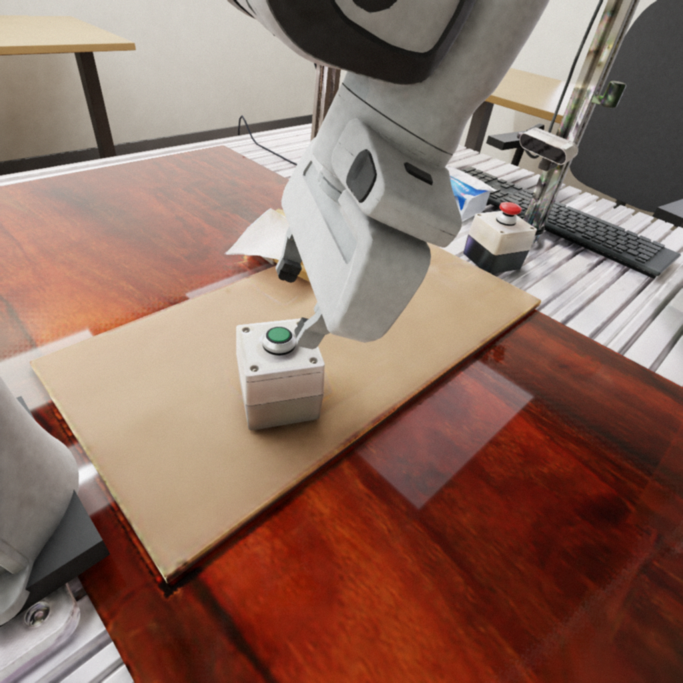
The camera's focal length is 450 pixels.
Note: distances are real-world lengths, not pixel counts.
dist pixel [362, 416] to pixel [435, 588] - 165 mm
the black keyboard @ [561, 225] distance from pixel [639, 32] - 1071 mm
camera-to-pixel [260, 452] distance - 411 mm
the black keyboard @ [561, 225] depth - 827 mm
